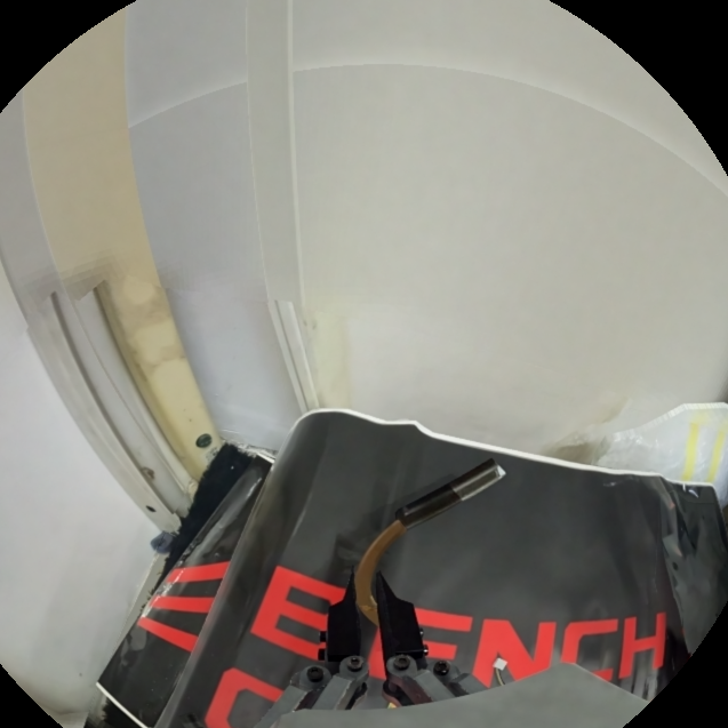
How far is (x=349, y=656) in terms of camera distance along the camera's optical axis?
0.219 ft

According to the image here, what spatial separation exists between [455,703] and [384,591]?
0.109m

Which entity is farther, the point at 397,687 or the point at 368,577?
the point at 368,577

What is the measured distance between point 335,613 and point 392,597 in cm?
2.6

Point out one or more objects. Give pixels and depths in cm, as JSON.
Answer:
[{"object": "heat pipe", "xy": [448, 496], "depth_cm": 16.0}]

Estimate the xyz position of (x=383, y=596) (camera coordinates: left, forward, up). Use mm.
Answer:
(-10, 100, -96)

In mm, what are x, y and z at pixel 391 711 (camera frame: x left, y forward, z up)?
(-4, 17, -37)

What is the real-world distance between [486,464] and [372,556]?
0.096 m

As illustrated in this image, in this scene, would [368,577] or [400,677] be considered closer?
[400,677]

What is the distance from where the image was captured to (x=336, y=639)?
2.97 inches

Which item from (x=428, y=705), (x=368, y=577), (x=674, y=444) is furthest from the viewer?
(x=674, y=444)

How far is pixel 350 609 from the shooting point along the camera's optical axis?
0.092 meters

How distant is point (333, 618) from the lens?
0.086 m

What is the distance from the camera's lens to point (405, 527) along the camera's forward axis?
143mm

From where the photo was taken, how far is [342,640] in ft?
0.246

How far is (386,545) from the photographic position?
13.5 centimetres

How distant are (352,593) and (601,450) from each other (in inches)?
11.30

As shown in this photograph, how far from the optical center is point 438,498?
15.8 cm
